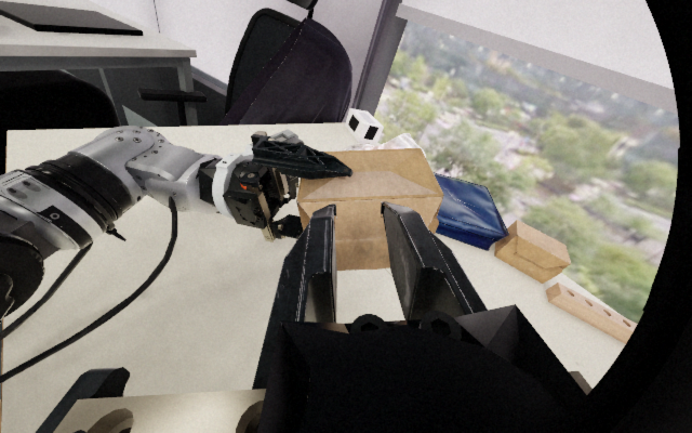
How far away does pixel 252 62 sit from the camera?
1129mm

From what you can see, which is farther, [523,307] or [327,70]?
[327,70]

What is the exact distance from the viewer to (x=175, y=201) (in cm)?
22.1

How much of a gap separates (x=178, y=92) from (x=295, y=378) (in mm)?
1473

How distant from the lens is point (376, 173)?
7.22 inches

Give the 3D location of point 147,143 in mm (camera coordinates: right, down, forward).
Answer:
(-187, -69, 225)

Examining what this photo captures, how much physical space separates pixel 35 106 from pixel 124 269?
1131 millimetres

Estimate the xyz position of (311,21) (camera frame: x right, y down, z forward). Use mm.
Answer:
(-113, -650, 793)

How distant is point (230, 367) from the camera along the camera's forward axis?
0.243 metres

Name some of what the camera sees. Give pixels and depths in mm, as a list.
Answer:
- white box (367, 127): 737 mm
- closed brown cardboard box (549, 257): 456 mm
- long wooden block (599, 312): 424 mm

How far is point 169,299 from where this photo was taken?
273 millimetres

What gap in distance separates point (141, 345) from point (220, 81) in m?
1.569

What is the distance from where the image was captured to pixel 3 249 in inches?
5.58

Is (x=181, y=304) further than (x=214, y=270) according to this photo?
No

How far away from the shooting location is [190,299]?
28.0cm

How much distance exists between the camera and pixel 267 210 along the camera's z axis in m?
0.215

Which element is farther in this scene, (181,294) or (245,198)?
(181,294)

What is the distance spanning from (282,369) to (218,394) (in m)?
0.014
